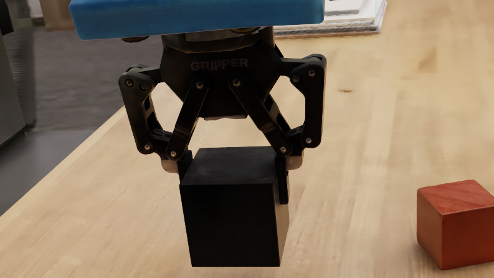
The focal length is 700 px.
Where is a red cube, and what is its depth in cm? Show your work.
Pixel: (451, 213)
Edge pixels: (453, 182), (466, 266)
Apparent size = √((466 − 453)² + (266 − 182)²) = 85 px
Real size ≈ 7.0 cm
Distance = focal length × real size ÷ apparent size = 700 × 7.0 ÷ 85 = 57.6 cm
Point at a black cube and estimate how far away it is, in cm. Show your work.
Pixel: (230, 222)
Edge pixels: (232, 147), (236, 266)
Apparent size = √((236 − 232)² + (266 − 147)²) = 119 px
Real size ≈ 9.1 cm
Distance = focal length × real size ÷ apparent size = 700 × 9.1 ÷ 119 = 53.5 cm
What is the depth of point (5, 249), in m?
0.656
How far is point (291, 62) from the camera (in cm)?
46.2
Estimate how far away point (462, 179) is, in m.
0.690
